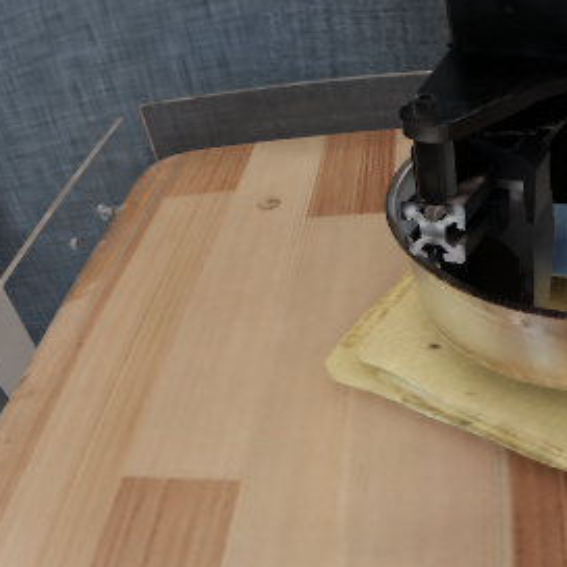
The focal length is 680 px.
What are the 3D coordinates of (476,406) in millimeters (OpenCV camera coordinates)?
(43, 27, 145)

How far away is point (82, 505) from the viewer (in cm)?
15.1

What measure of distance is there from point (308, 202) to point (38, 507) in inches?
5.42

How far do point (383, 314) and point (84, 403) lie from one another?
0.085 meters

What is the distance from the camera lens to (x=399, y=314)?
173 mm

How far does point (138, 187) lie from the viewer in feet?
0.911

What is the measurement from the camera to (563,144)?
16.5cm

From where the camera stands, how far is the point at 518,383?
14.7 centimetres

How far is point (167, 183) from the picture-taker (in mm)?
275

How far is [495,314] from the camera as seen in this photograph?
135mm

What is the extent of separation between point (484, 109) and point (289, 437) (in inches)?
3.43

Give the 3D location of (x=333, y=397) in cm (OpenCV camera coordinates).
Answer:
(1.2, 2.8, 16.4)

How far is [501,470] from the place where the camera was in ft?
0.448

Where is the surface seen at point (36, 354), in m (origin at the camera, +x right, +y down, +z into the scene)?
(-0.077, 0.021, 0.202)

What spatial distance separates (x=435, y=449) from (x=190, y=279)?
103 mm

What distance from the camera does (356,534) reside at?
0.132m

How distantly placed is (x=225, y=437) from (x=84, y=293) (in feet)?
0.292
